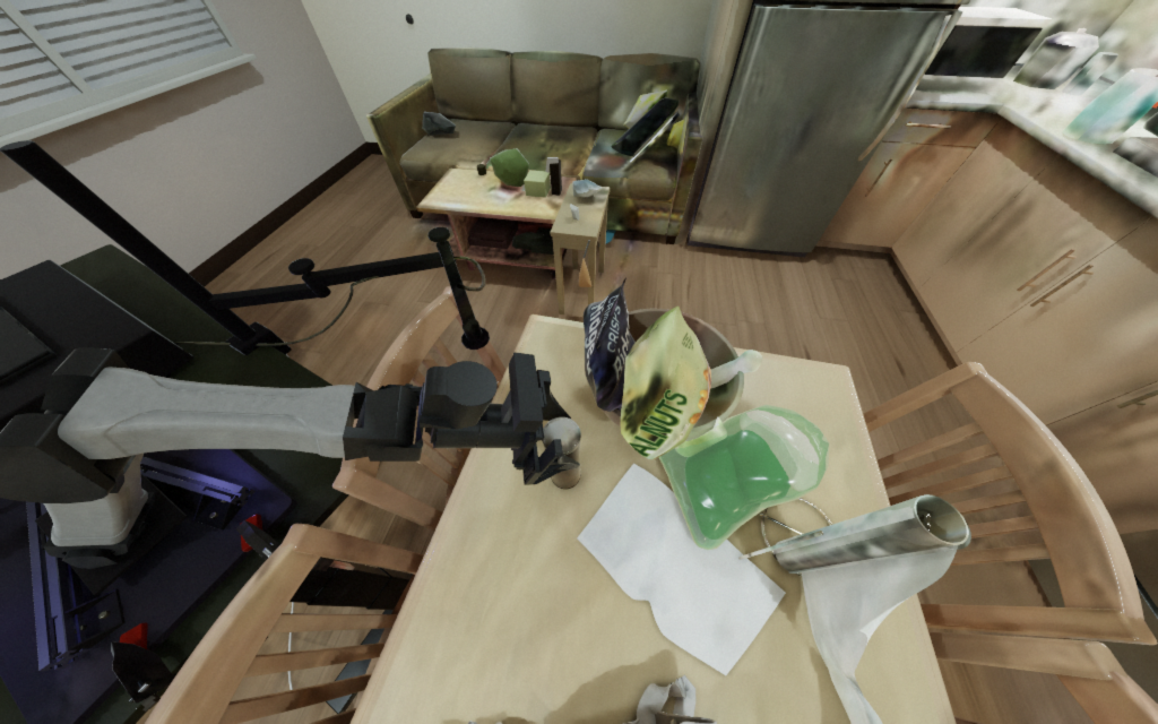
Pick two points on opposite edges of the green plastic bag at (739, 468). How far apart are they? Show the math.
Real size ≈ 23.9 cm
Edge pixels: (679, 505), (815, 424)
Size in pixels = sqrt((815 - 679)^2 + (505 - 424)^2) = 158 px
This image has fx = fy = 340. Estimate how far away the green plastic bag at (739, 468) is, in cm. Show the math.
Depth = focal length * real size / size in pixels = 340 * 23.9 / 158 = 51.4 cm
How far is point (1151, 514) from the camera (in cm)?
97.1
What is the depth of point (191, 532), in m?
0.508
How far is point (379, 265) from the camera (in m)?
0.661
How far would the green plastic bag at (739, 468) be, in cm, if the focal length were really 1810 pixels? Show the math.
Depth = focal length * real size / size in pixels = 1810 * 23.9 / 158 = 273.8 cm
